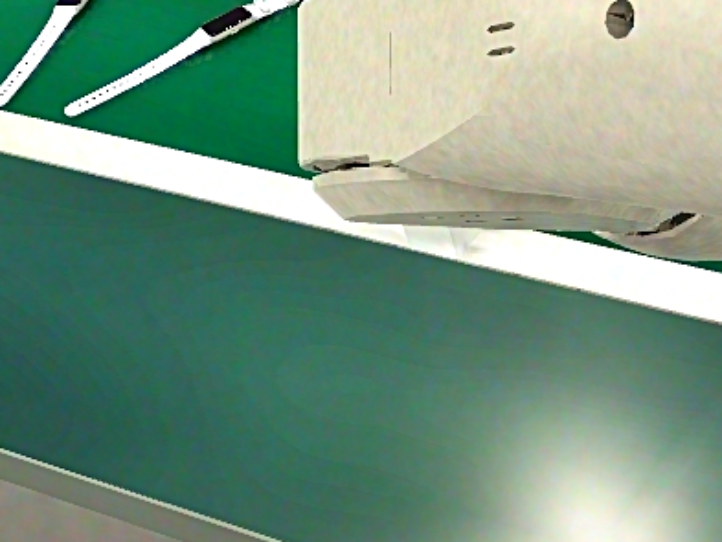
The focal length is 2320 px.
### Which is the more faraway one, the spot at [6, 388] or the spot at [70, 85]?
The spot at [70, 85].

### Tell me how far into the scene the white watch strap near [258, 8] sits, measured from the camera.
1.95 m.

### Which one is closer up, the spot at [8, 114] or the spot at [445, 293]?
The spot at [445, 293].

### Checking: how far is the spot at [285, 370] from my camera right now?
1.58 m.

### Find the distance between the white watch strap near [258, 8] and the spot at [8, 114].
0.22 m.

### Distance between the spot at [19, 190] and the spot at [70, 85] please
0.14 m.

